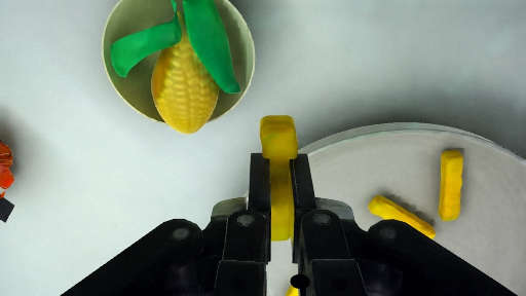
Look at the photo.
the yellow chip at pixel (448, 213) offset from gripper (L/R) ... right 12.2 centimetres
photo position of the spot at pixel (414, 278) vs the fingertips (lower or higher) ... lower
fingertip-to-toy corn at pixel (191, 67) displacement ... left 4.2 centimetres / up 1.2 centimetres / forward 8.3 centimetres
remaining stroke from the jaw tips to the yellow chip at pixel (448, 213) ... 11.7 centimetres
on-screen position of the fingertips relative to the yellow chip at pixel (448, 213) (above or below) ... above
